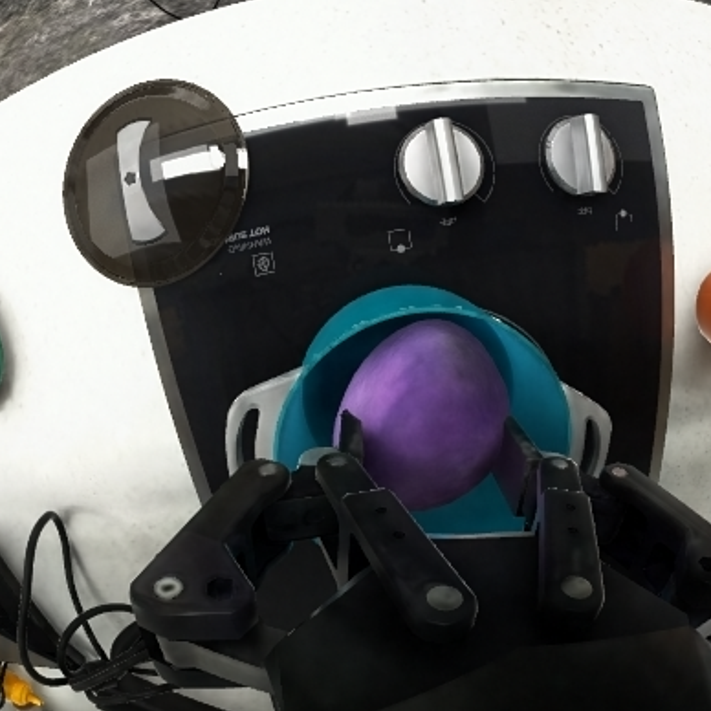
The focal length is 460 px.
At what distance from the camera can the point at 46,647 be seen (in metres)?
0.31

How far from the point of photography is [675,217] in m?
0.22

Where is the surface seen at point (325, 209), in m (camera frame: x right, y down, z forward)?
(-0.014, -0.071, 0.216)

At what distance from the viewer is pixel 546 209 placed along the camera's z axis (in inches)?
8.42

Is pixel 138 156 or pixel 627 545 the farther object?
pixel 138 156

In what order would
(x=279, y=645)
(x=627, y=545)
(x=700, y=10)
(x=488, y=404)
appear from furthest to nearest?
1. (x=700, y=10)
2. (x=488, y=404)
3. (x=627, y=545)
4. (x=279, y=645)

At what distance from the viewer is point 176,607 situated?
6.6 cm

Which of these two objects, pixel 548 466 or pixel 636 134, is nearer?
pixel 548 466

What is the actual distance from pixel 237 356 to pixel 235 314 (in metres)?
0.02

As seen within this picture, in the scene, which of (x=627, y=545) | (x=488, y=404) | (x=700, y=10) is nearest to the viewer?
(x=627, y=545)

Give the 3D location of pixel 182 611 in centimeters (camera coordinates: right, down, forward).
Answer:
(-3.0, 4.3, 6.6)

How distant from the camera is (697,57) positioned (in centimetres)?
18.6

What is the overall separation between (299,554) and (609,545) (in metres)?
0.20

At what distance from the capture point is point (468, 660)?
6.1 centimetres

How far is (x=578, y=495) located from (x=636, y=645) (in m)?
0.06

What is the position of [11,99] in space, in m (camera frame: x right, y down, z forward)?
(-0.209, -0.162, 0.197)

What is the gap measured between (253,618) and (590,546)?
0.07m

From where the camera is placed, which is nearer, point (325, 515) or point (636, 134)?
point (325, 515)

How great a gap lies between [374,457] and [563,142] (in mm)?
178

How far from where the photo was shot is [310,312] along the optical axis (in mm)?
230

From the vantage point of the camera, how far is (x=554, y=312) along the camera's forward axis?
229 mm

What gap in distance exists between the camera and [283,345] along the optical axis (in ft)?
0.77

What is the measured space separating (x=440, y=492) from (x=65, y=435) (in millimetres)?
244
